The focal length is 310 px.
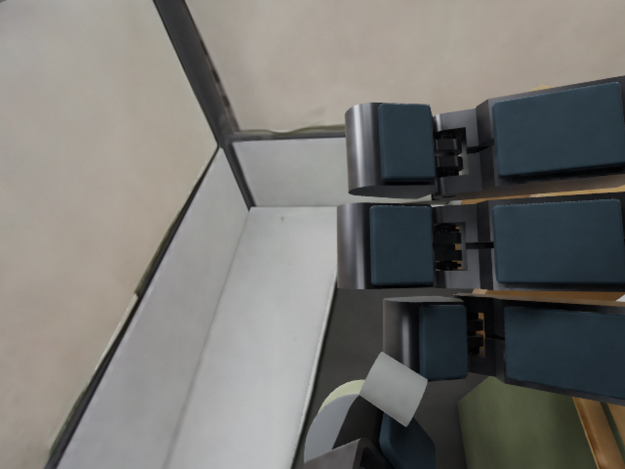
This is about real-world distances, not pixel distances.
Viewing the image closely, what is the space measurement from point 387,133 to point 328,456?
8.6 cm

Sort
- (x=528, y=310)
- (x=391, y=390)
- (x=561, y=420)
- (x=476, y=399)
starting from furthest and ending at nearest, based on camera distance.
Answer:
1. (x=476, y=399)
2. (x=561, y=420)
3. (x=528, y=310)
4. (x=391, y=390)

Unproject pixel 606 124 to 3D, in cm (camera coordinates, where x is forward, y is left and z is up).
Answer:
(7.5, -7.7, 2.9)

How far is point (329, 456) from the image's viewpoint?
0.078 m

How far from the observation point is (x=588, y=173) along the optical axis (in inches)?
3.06

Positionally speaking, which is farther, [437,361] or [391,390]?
[437,361]

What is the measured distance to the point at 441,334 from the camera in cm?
9.3

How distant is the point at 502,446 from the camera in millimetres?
197

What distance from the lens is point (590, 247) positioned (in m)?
0.076

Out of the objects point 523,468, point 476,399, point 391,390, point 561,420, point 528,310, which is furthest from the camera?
point 476,399

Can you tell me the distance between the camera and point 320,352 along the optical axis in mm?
349

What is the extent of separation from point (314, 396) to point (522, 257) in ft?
0.969

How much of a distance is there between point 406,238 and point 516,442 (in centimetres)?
18.5

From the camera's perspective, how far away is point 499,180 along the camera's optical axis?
0.085m

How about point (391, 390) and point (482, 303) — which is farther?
point (482, 303)

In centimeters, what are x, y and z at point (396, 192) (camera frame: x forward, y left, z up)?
(9.6, -2.8, 1.3)

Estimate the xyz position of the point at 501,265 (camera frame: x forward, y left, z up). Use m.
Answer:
(0.083, -0.054, -0.009)

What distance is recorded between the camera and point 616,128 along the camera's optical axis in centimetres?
7.4

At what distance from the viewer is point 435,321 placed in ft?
0.304

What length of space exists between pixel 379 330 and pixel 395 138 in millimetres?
309

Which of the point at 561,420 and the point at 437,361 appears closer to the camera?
the point at 437,361

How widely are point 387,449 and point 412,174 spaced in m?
0.073
